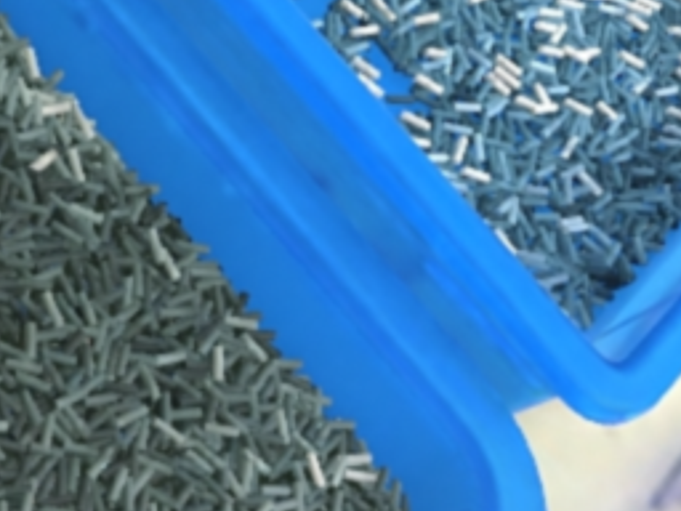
### From the camera's point of view, is the spot at (x=440, y=102) or the spot at (x=17, y=232) farther away?
the spot at (x=440, y=102)

### How far does the spot at (x=410, y=461) lie from the point of view of this shot?
about 17.1 inches

### Is the spot at (x=147, y=270) at less than 20 inches from the camera? True or false?
true

### How far back from the lens is the spot at (x=392, y=352)?
about 16.9 inches

### Say the depth of the spot at (x=317, y=344).
about 17.1 inches

### Let me know the depth of the spot at (x=453, y=142).
about 19.4 inches

